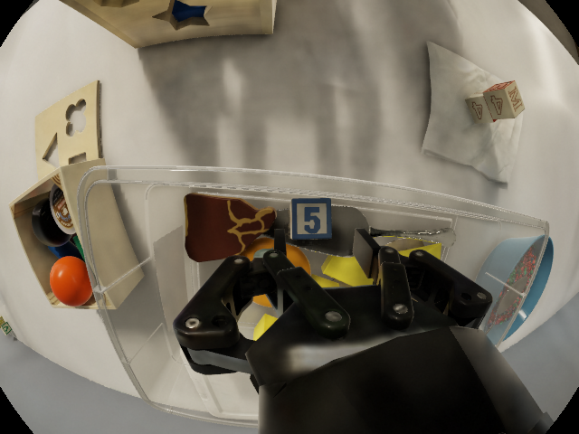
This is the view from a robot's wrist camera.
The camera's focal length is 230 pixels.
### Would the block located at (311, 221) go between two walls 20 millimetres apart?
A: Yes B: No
B

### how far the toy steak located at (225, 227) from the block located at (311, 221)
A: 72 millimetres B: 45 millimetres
A

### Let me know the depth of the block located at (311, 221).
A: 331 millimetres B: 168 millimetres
B

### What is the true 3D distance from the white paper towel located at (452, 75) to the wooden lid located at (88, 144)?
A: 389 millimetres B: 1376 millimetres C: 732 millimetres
A

